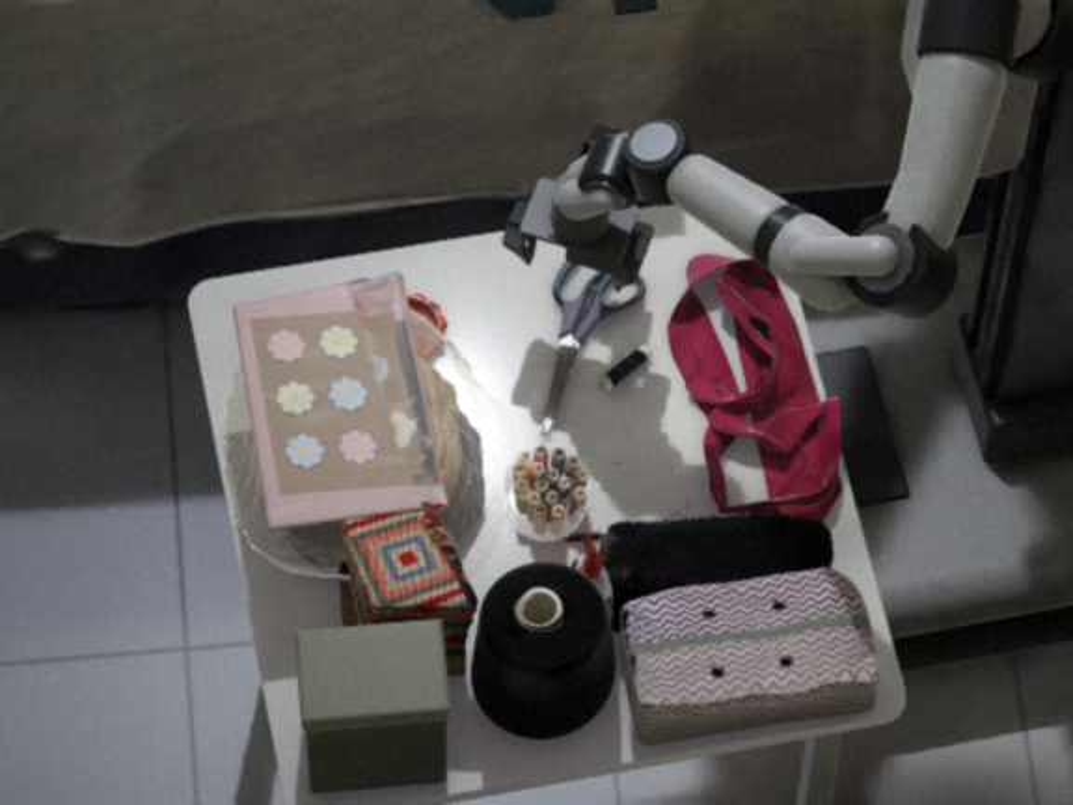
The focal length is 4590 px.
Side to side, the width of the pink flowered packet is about 0.17 metres.
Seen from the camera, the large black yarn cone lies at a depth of 4.21 metres.
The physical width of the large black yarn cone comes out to 0.13 metres.
